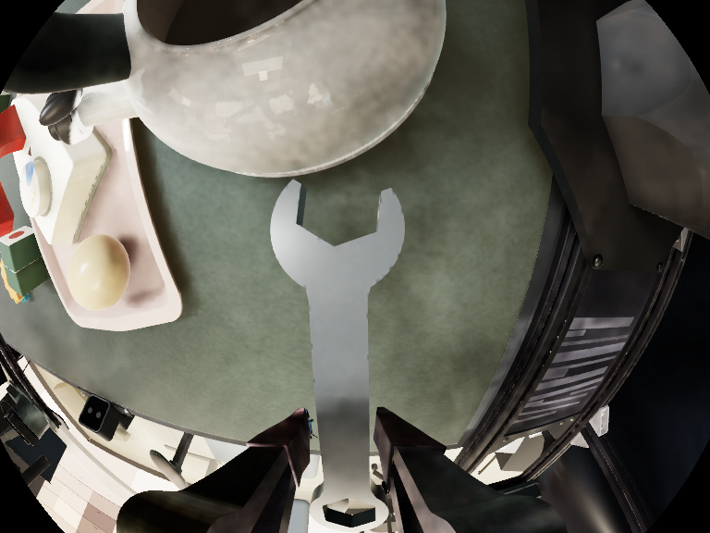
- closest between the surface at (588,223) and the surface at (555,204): The surface at (588,223)
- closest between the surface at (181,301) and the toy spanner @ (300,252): The toy spanner @ (300,252)
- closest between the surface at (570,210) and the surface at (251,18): The surface at (251,18)
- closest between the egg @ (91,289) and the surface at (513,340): The egg @ (91,289)
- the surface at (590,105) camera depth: 7.1 centimetres
